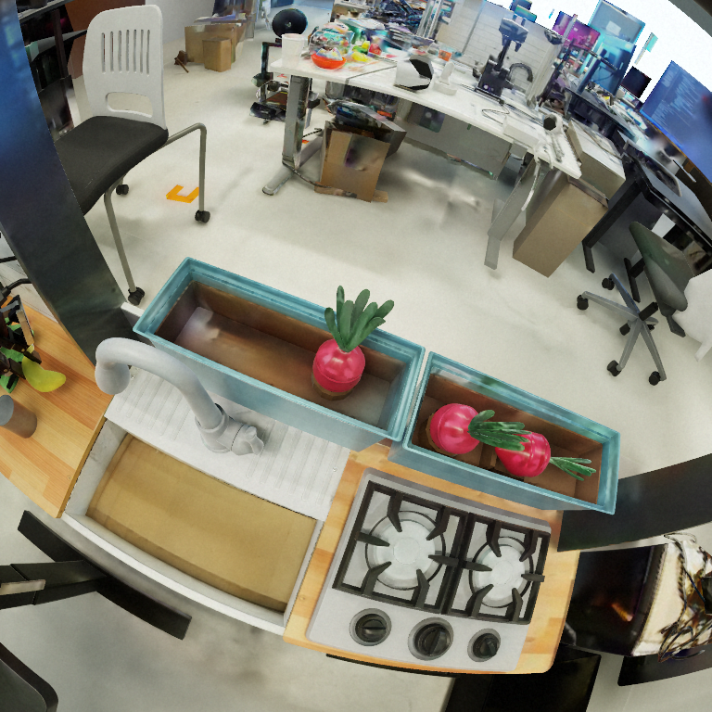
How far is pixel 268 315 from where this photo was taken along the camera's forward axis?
1.176 feet

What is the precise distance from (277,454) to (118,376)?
218 mm

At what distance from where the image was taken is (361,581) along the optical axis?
1.192ft

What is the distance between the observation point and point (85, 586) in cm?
57.1

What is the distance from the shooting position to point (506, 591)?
0.374m

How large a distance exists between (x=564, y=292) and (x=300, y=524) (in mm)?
1629

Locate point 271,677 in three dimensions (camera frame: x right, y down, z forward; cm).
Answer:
(-22.6, 85.6, 67.6)

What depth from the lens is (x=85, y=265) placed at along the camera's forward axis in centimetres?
28.2

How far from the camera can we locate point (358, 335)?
0.302m

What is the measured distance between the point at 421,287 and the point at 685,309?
1173 mm

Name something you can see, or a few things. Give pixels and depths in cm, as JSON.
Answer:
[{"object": "sink faucet", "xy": [147, 358], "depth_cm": 23.4}]

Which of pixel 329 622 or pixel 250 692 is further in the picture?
pixel 250 692

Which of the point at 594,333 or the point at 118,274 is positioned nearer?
the point at 118,274

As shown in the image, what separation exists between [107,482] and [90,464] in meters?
0.059

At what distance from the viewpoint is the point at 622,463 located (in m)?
1.180

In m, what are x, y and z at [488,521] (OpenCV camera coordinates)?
(0.171, 0.214, 0.414)

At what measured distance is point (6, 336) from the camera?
0.980 feet
